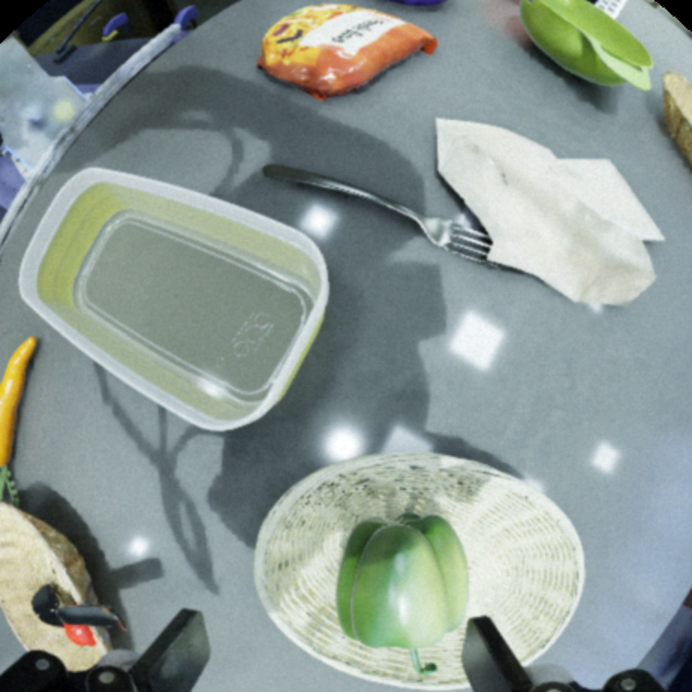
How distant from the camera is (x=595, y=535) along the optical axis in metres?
0.20

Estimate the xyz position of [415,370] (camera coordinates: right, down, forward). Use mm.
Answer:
(47, 16, 224)

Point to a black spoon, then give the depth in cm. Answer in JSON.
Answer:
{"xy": [50, 604], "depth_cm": 17.8}

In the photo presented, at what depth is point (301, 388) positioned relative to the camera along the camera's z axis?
8.78 inches

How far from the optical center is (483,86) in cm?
26.6

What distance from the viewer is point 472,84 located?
266 millimetres

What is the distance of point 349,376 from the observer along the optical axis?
0.734 feet

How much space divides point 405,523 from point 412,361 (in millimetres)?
105

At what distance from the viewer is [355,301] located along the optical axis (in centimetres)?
23.1

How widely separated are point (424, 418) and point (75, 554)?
324mm

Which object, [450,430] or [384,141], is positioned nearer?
[450,430]

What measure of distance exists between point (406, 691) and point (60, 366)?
42.9 cm

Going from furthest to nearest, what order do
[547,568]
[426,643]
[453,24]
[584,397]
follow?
[453,24]
[584,397]
[547,568]
[426,643]

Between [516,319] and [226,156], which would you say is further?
[226,156]

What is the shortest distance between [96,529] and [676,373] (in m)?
0.57

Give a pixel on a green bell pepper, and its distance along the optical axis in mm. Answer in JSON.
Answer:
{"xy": [384, 565], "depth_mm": 143}

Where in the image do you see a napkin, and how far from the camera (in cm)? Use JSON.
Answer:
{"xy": [590, 214], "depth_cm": 21.9}

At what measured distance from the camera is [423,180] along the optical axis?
0.25m

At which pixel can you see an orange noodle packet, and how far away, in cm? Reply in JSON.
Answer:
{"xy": [337, 38], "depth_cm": 23.3}

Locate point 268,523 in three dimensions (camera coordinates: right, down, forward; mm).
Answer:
(-42, 94, 160)

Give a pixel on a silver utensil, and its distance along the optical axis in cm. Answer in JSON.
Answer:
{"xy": [435, 226], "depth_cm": 23.5}

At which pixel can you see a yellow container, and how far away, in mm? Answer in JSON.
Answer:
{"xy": [226, 357], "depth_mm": 224}

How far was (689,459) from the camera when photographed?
0.21 meters
